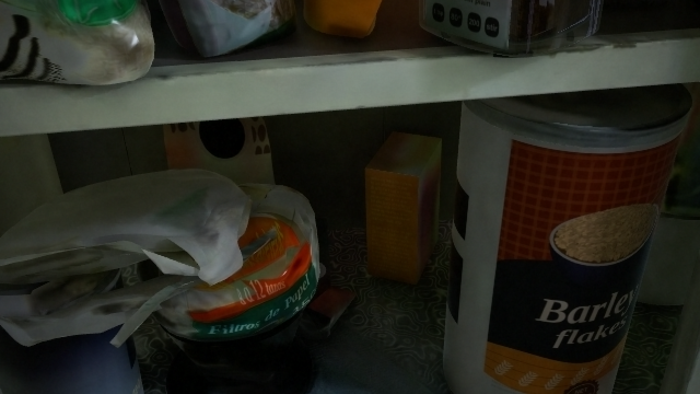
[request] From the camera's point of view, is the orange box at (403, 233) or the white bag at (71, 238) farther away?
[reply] the orange box
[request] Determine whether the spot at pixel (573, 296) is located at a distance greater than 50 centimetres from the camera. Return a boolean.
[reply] false
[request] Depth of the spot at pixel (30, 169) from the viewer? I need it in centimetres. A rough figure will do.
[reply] about 57 centimetres
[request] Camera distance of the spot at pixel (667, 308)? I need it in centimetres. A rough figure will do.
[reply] about 59 centimetres
